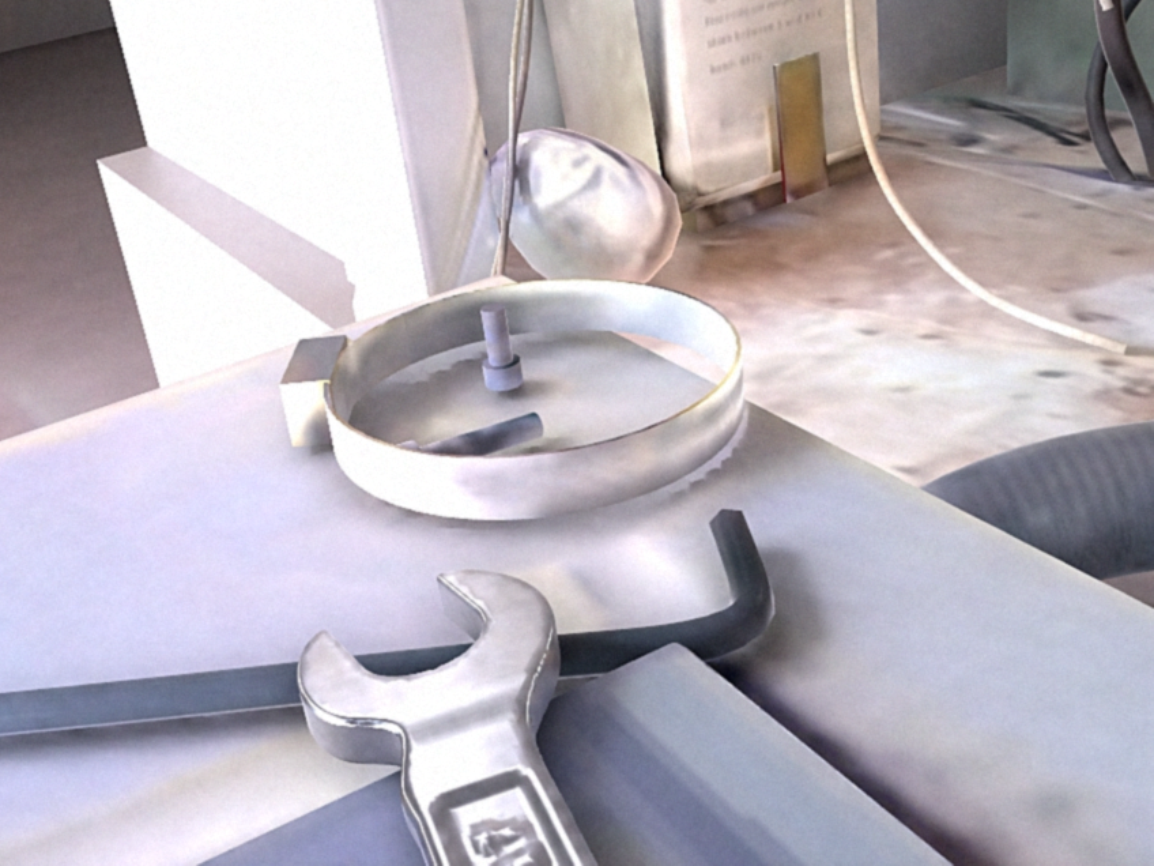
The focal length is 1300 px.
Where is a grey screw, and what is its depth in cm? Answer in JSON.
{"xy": [498, 365], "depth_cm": 26.5}
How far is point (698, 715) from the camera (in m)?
0.159
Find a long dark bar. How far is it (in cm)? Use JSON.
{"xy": [134, 701], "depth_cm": 18.2}
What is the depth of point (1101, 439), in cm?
44.4
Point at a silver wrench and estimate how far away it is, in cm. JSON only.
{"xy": [463, 793], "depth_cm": 14.3}
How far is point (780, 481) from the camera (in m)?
0.220
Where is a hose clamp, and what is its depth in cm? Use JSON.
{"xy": [585, 479], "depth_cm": 21.5}
